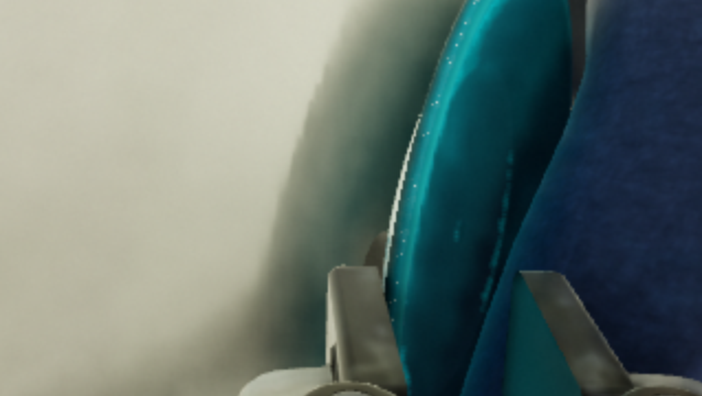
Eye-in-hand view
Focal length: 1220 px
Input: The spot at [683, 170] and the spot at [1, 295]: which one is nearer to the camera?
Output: The spot at [1, 295].
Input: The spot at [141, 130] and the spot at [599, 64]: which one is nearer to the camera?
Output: The spot at [141, 130].
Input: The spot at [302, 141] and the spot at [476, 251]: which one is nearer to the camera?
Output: The spot at [302, 141].
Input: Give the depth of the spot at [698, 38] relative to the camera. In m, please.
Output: 0.199 m.
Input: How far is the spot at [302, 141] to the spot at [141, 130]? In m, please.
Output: 0.037 m.
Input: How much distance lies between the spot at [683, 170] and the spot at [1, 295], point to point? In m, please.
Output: 0.110 m.
